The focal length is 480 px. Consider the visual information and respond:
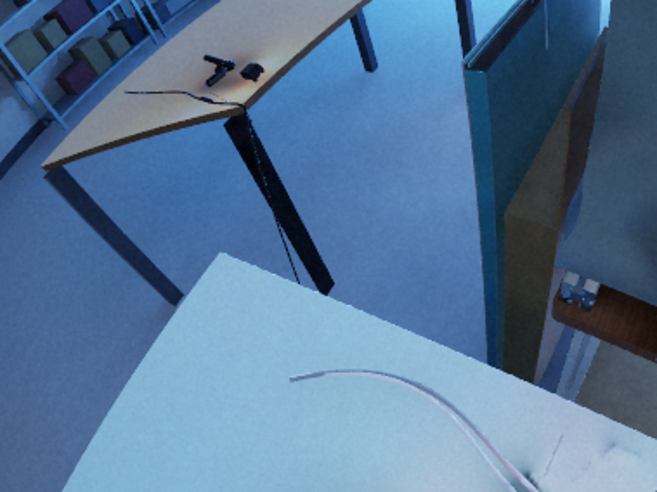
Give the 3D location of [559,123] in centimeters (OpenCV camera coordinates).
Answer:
(36.4, -21.3, 70.9)

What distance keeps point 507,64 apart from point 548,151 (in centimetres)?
20.8

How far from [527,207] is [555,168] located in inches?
3.57

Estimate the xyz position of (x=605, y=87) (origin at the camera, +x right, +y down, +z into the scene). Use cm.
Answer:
(18.3, -11.8, 28.3)

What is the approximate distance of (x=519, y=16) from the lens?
57.8 cm

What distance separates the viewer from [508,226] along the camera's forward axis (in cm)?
64.2

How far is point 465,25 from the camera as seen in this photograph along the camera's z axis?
5.691ft

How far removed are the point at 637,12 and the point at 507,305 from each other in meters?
0.645

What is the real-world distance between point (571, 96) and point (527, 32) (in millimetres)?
256

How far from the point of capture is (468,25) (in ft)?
5.672

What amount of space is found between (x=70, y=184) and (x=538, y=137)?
1179 millimetres

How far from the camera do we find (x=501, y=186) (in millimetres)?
642

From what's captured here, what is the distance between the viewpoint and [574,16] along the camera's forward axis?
2.348 feet

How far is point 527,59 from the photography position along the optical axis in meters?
0.579

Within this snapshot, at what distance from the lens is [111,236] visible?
1.400 m

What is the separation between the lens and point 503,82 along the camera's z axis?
532mm

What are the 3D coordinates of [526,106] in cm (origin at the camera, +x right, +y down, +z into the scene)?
(27.0, -20.8, 62.8)
